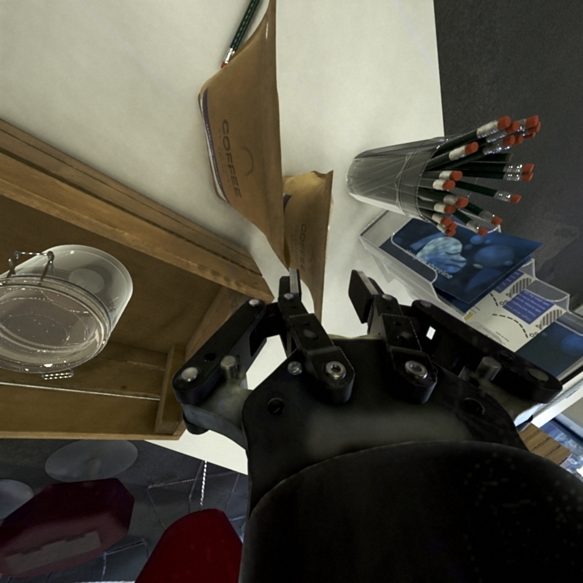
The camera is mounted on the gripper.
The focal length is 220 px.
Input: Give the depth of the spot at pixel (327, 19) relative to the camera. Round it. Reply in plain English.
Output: The spot at pixel (327, 19) is at a depth of 0.24 m.
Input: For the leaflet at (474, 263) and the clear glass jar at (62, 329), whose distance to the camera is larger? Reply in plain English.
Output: Out of the leaflet at (474, 263) and the clear glass jar at (62, 329), the one further from the camera is the leaflet.
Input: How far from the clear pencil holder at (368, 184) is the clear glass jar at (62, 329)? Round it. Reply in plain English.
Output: From the clear glass jar at (62, 329) to the clear pencil holder at (368, 184) it is 0.35 m.
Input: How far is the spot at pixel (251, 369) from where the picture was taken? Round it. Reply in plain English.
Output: From the viewpoint of this photo, the spot at pixel (251, 369) is 0.45 m away.
